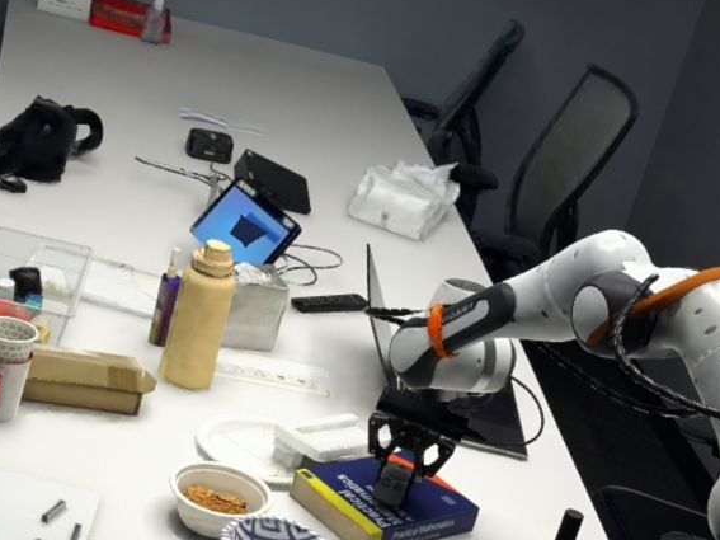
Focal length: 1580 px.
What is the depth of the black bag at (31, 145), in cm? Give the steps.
Real span: about 16.5 cm
Endpoints: (11, 122), (60, 177)
Span in pixels = sqrt((60 - 11)^2 + (177 - 122)^2) = 74 px
Depth = focal length * real span / span in pixels = 1580 * 16.5 / 74 = 352.3 cm
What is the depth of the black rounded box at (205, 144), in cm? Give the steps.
Real span: about 11.3 cm
Endpoints: (186, 141), (232, 150)
Span in pixels = sqrt((232 - 186)^2 + (150 - 141)^2) = 47 px
Depth = focal length * real span / span in pixels = 1580 * 11.3 / 47 = 379.9 cm
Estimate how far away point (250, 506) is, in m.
2.35
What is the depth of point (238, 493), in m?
2.37
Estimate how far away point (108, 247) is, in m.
3.22
